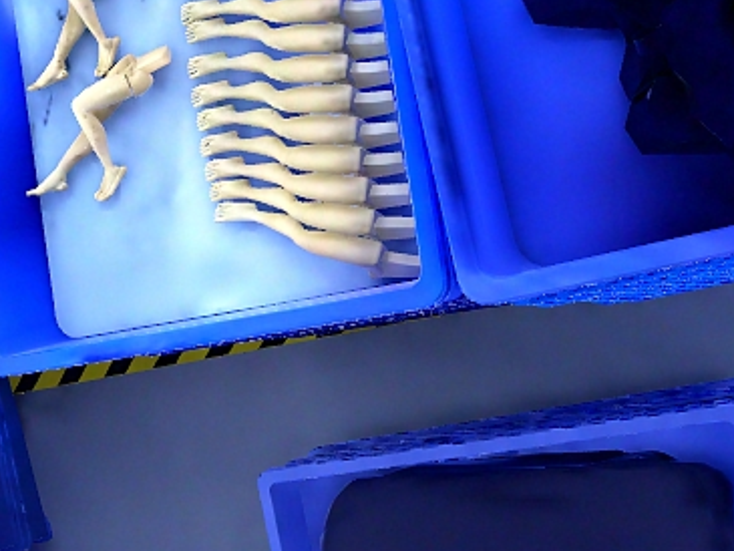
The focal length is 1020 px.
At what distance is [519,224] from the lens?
0.788 m

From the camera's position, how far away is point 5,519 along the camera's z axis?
1.840m

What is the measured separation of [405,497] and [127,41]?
759mm

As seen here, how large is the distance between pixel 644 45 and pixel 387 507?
35.07 inches

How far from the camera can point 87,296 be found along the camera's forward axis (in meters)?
1.027

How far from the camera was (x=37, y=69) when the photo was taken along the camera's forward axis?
1.049 meters

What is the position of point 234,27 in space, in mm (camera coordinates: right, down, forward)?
(-124, -231, 951)

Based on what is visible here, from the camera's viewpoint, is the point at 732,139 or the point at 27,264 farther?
the point at 27,264

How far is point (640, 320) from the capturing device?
1.540 m

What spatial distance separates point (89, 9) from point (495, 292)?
0.528 meters

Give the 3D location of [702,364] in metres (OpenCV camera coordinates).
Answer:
(0.481, 0.129, 1.511)

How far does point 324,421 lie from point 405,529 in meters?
0.325

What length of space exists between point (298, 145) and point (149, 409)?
101.8 centimetres

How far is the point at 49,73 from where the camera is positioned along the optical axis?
1021 millimetres

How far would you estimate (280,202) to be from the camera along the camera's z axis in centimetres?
92.4

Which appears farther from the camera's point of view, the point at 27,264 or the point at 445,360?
the point at 445,360

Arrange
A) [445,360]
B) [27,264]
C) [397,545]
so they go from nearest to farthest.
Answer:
[27,264] → [397,545] → [445,360]

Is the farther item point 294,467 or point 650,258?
point 294,467

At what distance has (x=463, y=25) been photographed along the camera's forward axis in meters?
0.802

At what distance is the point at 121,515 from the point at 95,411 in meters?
0.201

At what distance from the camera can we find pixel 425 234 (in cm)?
82.0

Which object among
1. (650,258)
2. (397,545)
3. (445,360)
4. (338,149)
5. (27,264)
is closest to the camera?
(650,258)

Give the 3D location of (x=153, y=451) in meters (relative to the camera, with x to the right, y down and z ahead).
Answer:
(-0.390, 0.322, 1.844)
